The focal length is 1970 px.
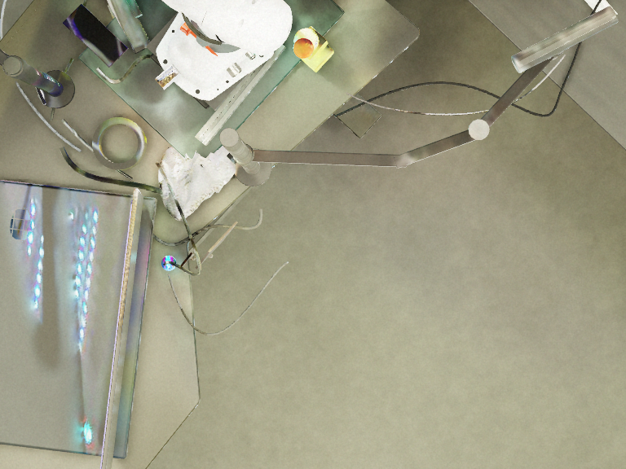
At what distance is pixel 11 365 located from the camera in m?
3.600

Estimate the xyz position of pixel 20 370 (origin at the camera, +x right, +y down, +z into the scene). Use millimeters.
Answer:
(-533, 247, 3599)

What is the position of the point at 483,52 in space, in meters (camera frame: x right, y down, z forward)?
(0.383, -0.409, 4.427)

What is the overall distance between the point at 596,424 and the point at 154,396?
122.7 centimetres

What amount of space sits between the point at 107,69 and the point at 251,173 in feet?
1.104

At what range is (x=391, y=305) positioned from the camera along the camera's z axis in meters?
4.431

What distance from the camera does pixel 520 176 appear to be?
442.3 centimetres

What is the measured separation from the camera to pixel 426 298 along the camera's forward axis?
442.9 cm

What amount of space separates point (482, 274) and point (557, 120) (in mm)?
384

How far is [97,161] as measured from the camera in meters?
3.622

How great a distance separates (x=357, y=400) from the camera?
4.433 metres

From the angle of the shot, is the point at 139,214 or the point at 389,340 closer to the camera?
the point at 139,214

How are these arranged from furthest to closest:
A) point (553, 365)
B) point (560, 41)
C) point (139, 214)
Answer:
1. point (553, 365)
2. point (139, 214)
3. point (560, 41)

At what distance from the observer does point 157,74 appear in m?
3.607

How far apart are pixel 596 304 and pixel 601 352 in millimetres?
106

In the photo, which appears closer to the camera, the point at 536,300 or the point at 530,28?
the point at 530,28

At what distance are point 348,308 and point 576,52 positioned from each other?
99.9 centimetres

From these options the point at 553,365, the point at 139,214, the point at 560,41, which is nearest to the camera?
the point at 560,41

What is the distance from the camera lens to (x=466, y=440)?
14.514 feet

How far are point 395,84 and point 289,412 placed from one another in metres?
0.776

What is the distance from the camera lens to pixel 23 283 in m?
3.599

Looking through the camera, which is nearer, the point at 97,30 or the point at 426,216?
the point at 97,30

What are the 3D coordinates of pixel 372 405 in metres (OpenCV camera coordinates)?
(0.134, 0.385, 4.432)
